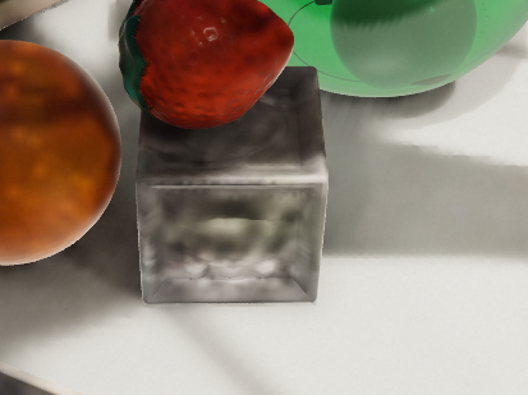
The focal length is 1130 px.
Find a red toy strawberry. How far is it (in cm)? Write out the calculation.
Pixel: (237, 54)
Opposite edges: (124, 19), (266, 90)
Size in pixels = sqrt((266 - 124)**2 + (90 - 19)**2) = 159 px
Physical size ~ 4.5 cm
Distance = focal length * physical size / size in pixels = 1130 * 4.5 / 159 = 32.0 cm
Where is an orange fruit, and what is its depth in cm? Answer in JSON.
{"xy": [4, 194], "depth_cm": 31.9}
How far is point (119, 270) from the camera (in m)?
0.363
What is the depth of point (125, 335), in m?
0.342
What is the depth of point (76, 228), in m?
0.340
